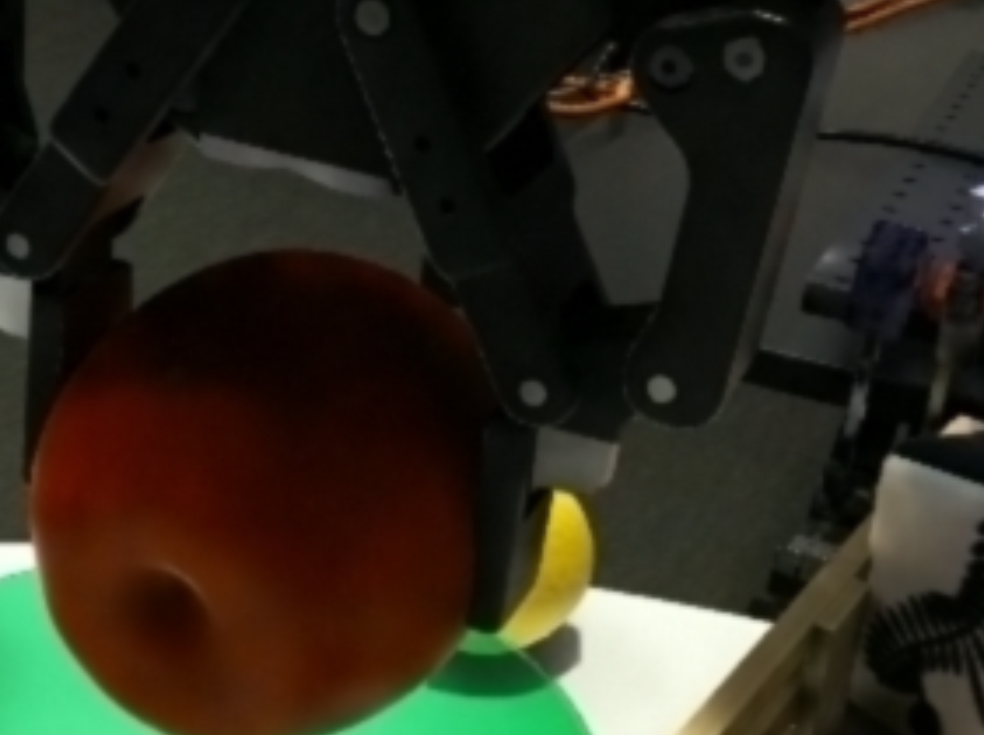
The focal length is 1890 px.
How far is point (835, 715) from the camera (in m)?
0.514
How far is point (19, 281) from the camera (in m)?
0.297
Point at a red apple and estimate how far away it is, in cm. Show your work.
Pixel: (183, 519)
Opposite edges: (31, 472), (472, 526)
Apparent size = √((472 − 31)² + (526 − 472)²) = 444 px
True size ≈ 6.6 cm
Depth = focal length × true size / apparent size = 1890 × 6.6 / 444 = 28.1 cm
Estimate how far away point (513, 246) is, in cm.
25.9
